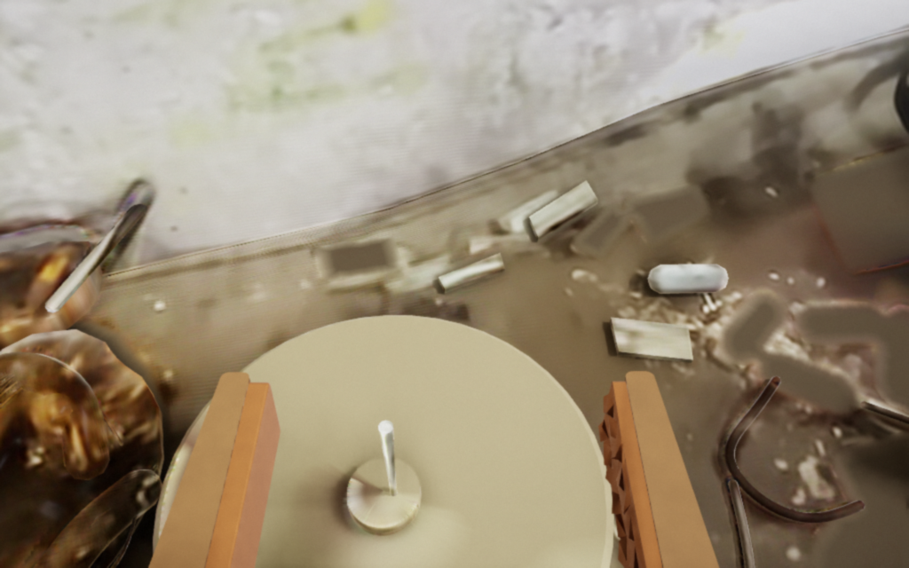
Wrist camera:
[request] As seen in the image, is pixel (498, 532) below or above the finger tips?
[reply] below
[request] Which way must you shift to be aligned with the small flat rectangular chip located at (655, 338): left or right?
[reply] right
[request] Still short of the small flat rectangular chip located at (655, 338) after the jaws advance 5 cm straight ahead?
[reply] yes
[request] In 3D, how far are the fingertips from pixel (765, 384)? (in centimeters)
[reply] 18.3
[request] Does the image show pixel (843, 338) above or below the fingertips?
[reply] above
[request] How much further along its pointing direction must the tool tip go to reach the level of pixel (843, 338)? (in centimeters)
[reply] 11.8
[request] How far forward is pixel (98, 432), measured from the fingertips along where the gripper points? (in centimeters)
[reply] 6.0
